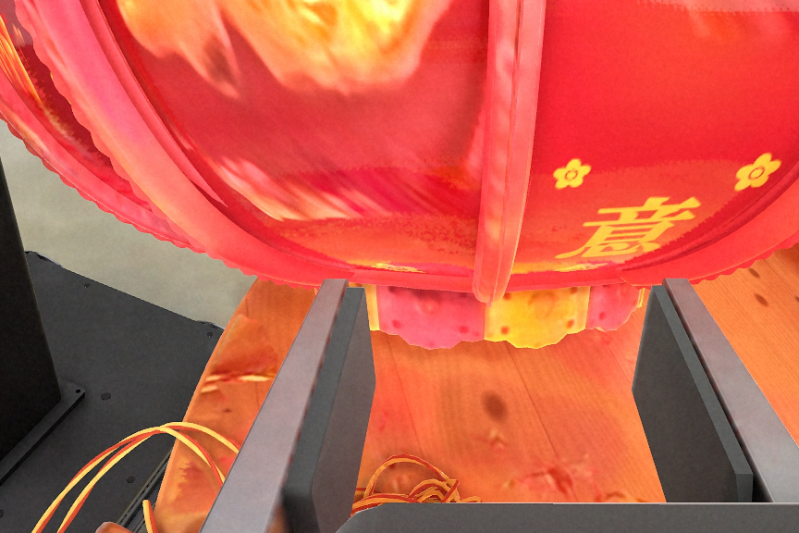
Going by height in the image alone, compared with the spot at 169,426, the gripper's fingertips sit higher.
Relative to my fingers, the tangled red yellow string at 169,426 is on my left.
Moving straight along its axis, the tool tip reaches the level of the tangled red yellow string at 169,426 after 7.5 inches.
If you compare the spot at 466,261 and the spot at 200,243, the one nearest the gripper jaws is the spot at 466,261.
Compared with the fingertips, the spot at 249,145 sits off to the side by 3.4 inches to the left.
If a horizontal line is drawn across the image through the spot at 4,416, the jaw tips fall above it.
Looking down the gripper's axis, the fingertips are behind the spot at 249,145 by 4.8 inches.
